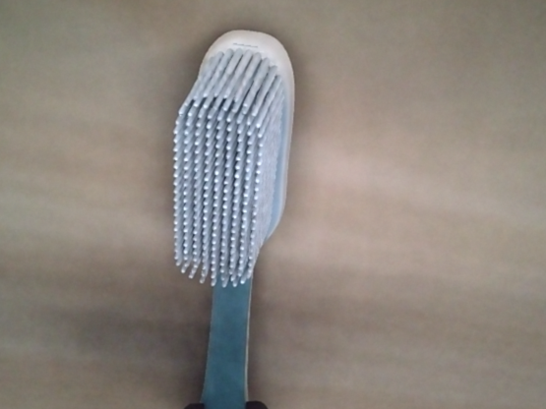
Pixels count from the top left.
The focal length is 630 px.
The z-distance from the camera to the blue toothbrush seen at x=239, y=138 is 2.6 inches.
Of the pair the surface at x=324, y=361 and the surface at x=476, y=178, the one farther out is the surface at x=324, y=361.
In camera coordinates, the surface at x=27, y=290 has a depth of 3.9 inches.
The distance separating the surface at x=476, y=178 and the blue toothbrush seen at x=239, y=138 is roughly 1.6 inches.
